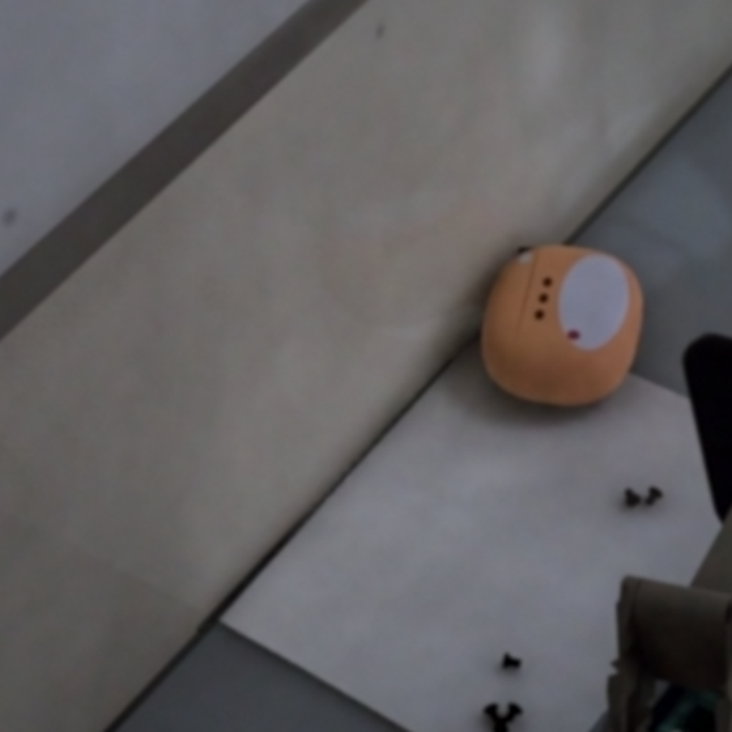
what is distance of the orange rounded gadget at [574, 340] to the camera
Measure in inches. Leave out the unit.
37.6
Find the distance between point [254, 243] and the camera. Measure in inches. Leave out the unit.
33.5
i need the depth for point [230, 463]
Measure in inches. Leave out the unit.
35.1
